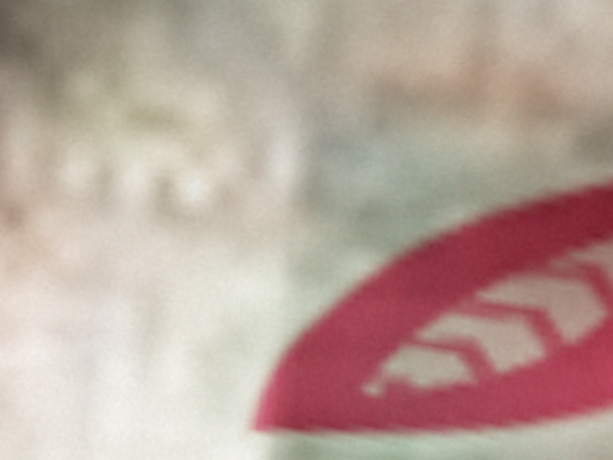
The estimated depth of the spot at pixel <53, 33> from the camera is nine centimetres.
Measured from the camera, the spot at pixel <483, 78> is nine centimetres away.
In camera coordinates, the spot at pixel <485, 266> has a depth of nine centimetres.
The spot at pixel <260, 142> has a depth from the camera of nine centimetres.
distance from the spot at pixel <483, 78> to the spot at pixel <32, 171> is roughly two centimetres
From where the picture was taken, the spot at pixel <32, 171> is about nine centimetres away.
